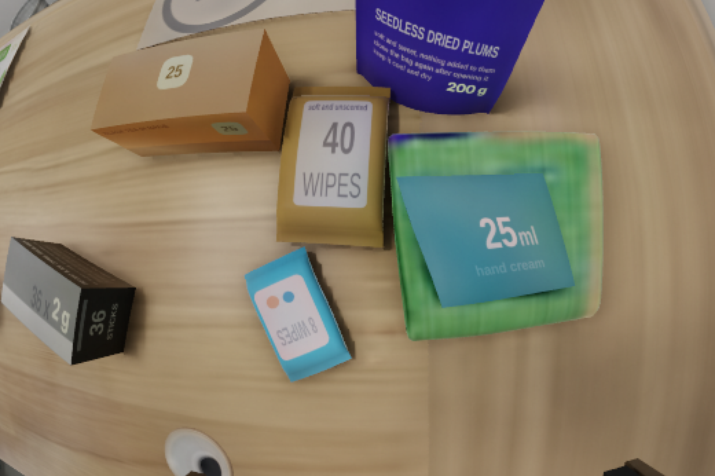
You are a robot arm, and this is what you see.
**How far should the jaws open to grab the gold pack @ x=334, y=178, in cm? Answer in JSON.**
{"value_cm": 7.8}

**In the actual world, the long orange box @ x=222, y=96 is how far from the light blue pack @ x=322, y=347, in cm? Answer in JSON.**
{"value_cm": 19.0}

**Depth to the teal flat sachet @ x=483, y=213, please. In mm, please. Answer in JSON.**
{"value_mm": 249}

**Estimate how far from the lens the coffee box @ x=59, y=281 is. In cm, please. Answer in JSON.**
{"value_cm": 20.1}

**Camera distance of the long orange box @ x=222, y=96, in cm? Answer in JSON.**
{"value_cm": 21.0}

